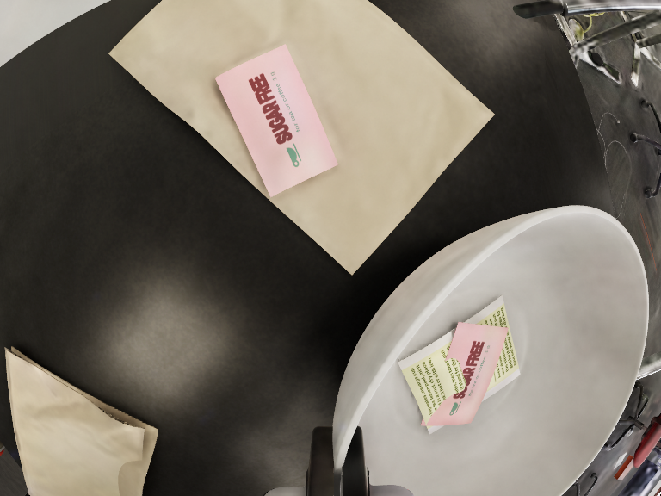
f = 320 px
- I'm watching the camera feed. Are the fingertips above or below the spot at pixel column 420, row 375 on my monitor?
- Below.
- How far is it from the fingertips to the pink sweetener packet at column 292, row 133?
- Around 12.3 cm.
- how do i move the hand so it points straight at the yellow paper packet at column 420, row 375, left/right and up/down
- 4.1 cm right / 0.4 cm up.
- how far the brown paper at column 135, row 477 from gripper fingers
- Around 13.9 cm.
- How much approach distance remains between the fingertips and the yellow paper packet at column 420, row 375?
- Around 4.5 cm.
